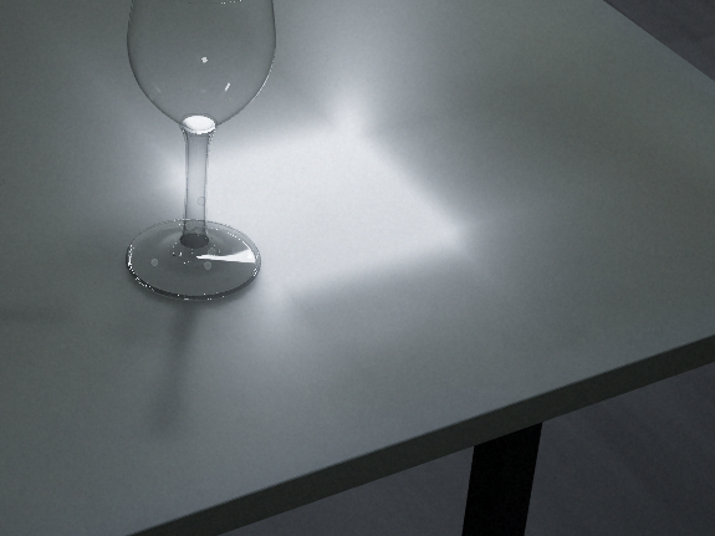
1. I'm checking: the surface at column 447, row 357 further than 40 cm from the camera? True or false?
True
2. I'm checking: the clear wine glass @ column 204, row 69 further than 47 cm from the camera? True or false?
True
3. I'm checking: the surface at column 90, row 235 further than 42 cm from the camera? True or false?
True
